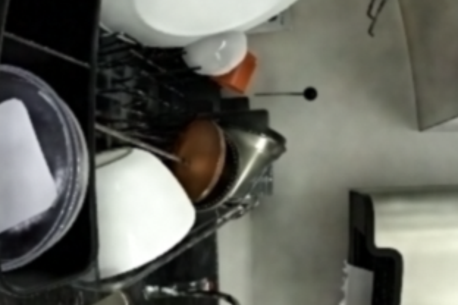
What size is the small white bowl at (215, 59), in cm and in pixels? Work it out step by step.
Actual size ~ 6.8 cm
Edges: (187, 64), (246, 44)
Apparent size = sqrt((246 - 187)**2 + (64 - 44)**2) = 62 px
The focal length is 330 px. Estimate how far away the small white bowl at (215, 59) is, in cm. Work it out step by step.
Depth = focal length * actual size / apparent size = 330 * 6.8 / 62 = 36.2 cm
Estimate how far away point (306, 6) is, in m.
0.518
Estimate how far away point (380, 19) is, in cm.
48.3
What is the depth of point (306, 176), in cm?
52.8
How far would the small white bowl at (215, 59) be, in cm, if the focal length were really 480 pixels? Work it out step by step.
Depth = focal length * actual size / apparent size = 480 * 6.8 / 62 = 52.6 cm
